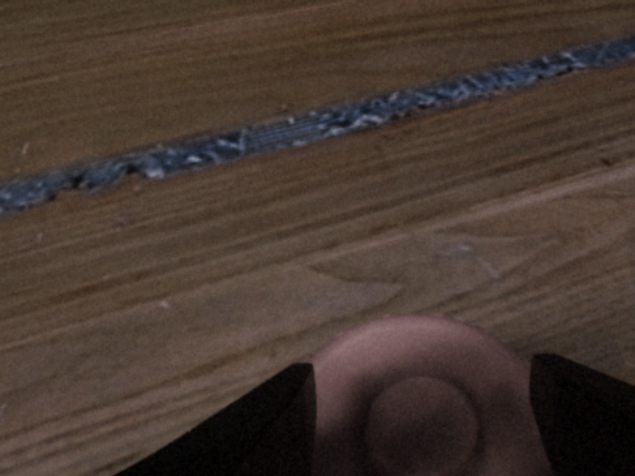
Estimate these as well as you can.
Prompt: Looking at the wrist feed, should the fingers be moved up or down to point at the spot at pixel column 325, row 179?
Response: up

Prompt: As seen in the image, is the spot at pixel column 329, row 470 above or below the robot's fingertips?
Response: below

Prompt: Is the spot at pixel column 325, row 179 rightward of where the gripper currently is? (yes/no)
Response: no

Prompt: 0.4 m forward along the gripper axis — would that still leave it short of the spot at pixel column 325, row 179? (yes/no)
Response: no

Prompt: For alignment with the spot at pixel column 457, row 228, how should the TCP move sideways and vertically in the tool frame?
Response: right: 0.027 m; up: 0.003 m

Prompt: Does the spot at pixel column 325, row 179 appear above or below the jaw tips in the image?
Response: above

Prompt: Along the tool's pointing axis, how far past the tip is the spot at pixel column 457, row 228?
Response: 0.132 m

